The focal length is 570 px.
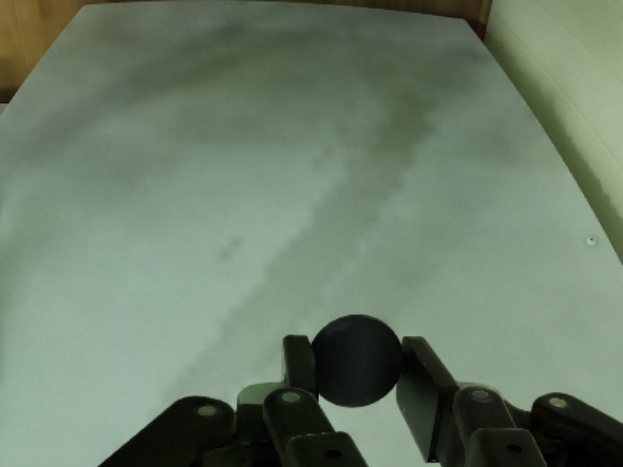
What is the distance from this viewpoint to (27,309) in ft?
1.389

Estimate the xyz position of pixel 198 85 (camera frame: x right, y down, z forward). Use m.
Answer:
(-0.142, -0.194, 0.722)

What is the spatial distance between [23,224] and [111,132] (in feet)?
0.561

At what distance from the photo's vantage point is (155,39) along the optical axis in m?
0.835

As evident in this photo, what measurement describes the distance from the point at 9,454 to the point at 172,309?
0.170 m

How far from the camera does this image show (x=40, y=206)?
1.709 ft

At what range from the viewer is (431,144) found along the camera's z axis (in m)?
0.658

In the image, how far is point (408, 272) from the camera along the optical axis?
49.5cm

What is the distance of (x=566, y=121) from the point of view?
2.536 feet

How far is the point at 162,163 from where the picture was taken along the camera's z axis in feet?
1.921

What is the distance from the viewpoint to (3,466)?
12.62 inches

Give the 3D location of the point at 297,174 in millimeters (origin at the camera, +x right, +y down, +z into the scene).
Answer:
(-14, -60, 587)

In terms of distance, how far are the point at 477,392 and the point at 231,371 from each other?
299 mm

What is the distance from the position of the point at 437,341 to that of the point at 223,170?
28.0cm

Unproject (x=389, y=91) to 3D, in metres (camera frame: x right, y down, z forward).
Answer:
(0.106, -0.190, 0.751)

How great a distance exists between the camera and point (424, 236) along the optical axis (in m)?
0.533
